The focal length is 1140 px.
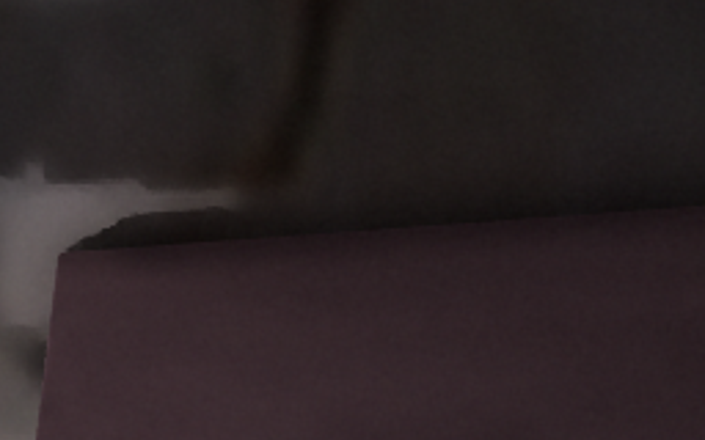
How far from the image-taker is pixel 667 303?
191mm

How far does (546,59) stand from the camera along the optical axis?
20.0 centimetres

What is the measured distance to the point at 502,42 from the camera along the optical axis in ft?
0.645

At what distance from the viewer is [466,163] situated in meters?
0.207

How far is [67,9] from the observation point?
182 mm

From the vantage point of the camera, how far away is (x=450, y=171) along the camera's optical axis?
20.7cm

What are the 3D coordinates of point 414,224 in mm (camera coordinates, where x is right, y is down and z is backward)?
(11, 1, -212)

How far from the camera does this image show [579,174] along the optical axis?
212 mm

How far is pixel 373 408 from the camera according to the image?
0.166 meters

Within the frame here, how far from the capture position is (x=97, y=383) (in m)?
0.170
